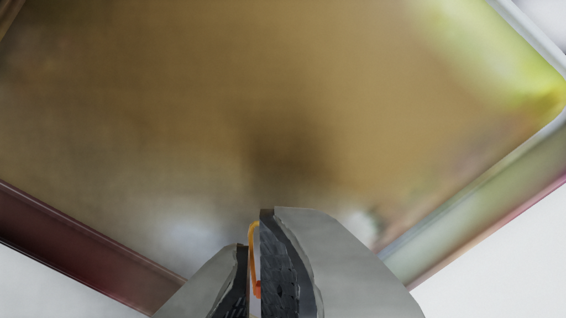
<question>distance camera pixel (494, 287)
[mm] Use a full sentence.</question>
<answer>The distance between the lens and pixel (494, 287) is 175 mm.</answer>
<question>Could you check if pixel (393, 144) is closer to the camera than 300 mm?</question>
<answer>yes</answer>
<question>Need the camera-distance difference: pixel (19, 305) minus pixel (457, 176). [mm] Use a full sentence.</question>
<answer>The depth of pixel (19, 305) exceeds that of pixel (457, 176) by 31 mm.</answer>
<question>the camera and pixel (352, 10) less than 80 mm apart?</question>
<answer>no</answer>
